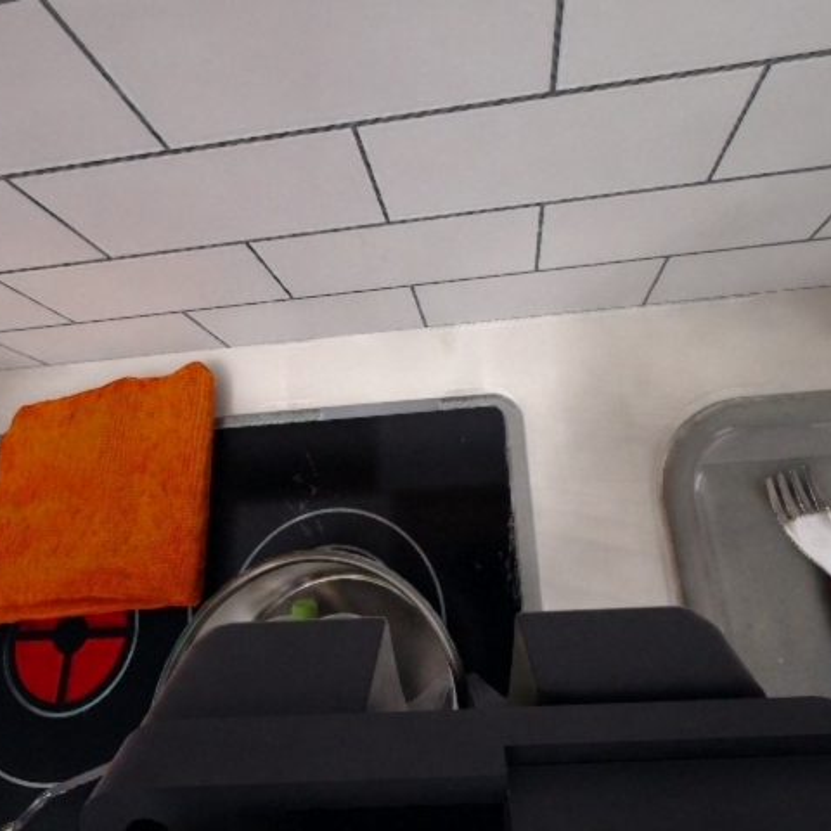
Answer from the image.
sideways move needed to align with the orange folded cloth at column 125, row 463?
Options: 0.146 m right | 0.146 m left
0.146 m left
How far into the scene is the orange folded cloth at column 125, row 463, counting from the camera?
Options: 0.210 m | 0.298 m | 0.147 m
0.210 m
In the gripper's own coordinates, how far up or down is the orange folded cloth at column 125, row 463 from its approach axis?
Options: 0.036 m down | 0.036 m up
0.036 m up
